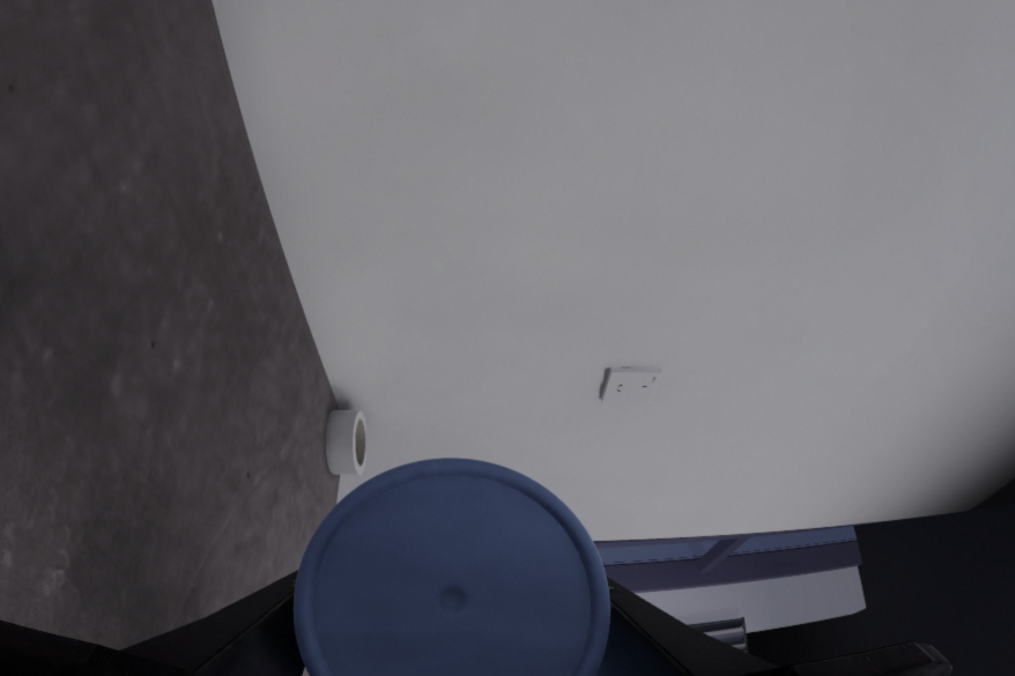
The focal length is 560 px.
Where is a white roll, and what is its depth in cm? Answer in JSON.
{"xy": [345, 422], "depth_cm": 88.3}
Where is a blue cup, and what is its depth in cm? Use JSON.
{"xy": [475, 578], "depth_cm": 9.4}
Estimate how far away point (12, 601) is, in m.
0.214
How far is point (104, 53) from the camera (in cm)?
25.6
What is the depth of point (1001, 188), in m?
0.490
